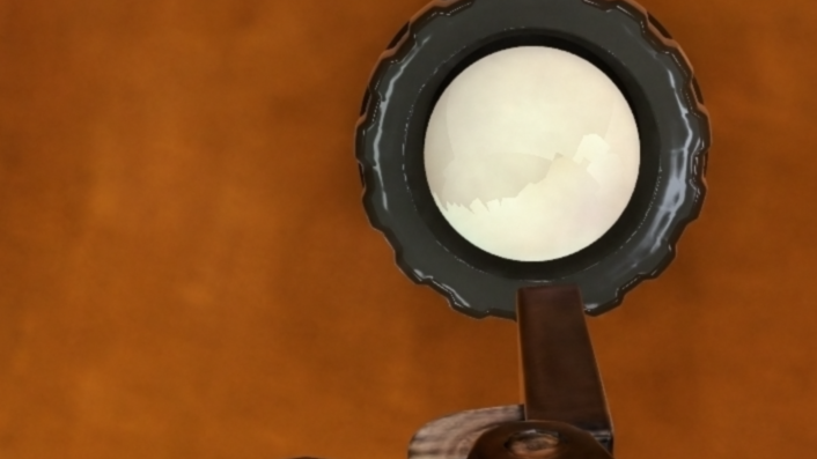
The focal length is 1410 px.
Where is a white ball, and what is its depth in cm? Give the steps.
Position in the image: (558, 120)
Endpoints: (424, 153), (639, 153)
Apparent span = 639 - 424 = 215 px
Actual span: about 3.4 cm
Distance from the camera = focal length * actual span / apparent span = 1410 * 3.4 / 215 = 22.3 cm
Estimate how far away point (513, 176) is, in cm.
21.5
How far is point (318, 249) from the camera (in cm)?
29.9
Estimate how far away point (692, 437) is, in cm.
29.8
